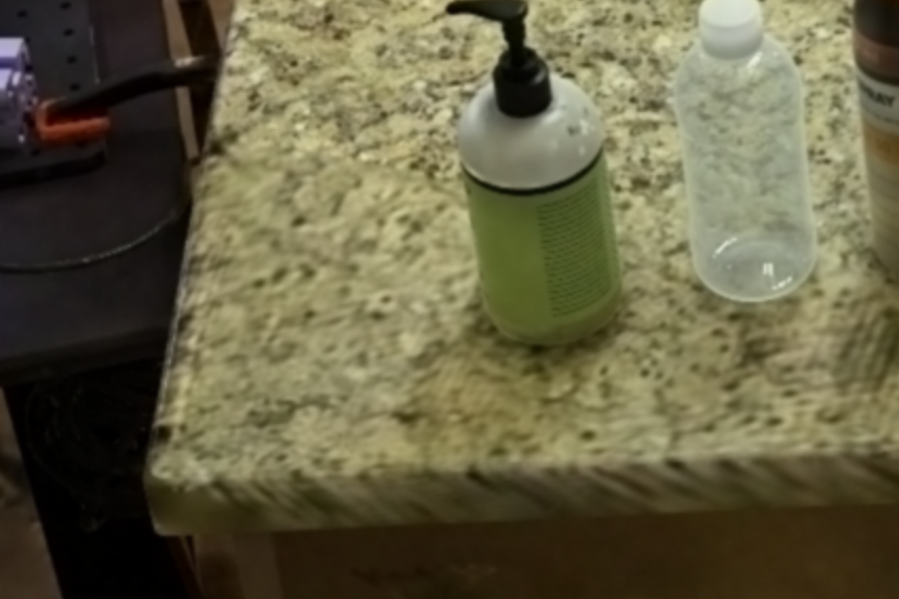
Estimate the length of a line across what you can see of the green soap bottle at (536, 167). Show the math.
True size ≈ 6.8 cm
Opposite edges: (462, 178), (607, 158)
Size in the image = √((607 − 462)² + (178 − 158)²) = 146 px
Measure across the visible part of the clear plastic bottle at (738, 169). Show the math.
True size ≈ 5.8 cm
Opposite edges: (683, 175), (807, 163)
Size in the image = √((807 − 683)² + (175 − 163)²) = 125 px
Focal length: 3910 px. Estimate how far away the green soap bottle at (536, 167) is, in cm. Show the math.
Depth = focal length × true size ÷ size in the image = 3910 × 6.8 ÷ 146 = 182.1 cm
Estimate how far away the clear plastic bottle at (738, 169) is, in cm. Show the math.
Depth = focal length × true size ÷ size in the image = 3910 × 5.8 ÷ 125 = 181.4 cm
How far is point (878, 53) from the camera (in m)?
1.773
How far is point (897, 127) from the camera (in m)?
1.798
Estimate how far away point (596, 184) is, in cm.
180.0
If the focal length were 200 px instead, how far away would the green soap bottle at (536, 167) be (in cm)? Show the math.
Depth = focal length × true size ÷ size in the image = 200 × 6.8 ÷ 146 = 9.3 cm
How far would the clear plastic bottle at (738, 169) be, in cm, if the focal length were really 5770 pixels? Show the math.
Depth = focal length × true size ÷ size in the image = 5770 × 5.8 ÷ 125 = 267.7 cm
